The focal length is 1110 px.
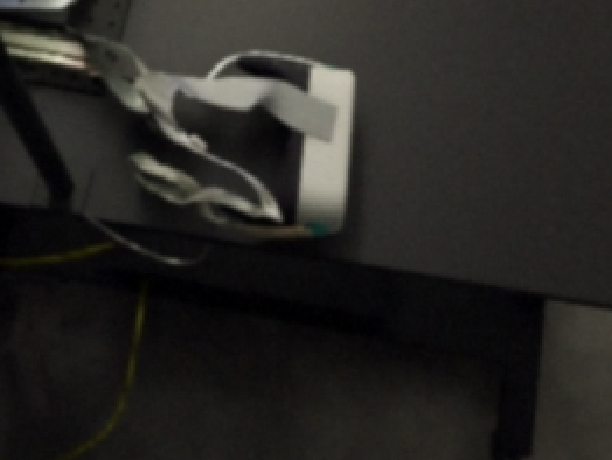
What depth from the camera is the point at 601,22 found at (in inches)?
52.16

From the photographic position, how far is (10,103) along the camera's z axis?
0.950 meters

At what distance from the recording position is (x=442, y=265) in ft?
4.012

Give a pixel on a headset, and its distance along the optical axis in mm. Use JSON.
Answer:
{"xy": [323, 92], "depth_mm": 1178}

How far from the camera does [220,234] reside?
1.216 meters

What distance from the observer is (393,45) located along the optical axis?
1.298 metres

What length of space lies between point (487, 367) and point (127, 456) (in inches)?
26.50

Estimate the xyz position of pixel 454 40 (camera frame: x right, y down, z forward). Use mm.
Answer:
(176, -225, 1305)

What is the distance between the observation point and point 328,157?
115.6cm

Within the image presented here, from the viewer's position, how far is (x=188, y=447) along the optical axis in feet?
6.592

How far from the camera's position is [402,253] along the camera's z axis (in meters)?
1.224

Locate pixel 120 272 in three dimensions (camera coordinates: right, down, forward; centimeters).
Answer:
(-32.0, 7.1, 191.6)

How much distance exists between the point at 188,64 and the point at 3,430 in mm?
991

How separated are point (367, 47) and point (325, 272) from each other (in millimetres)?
691

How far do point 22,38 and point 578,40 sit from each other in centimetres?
65.3
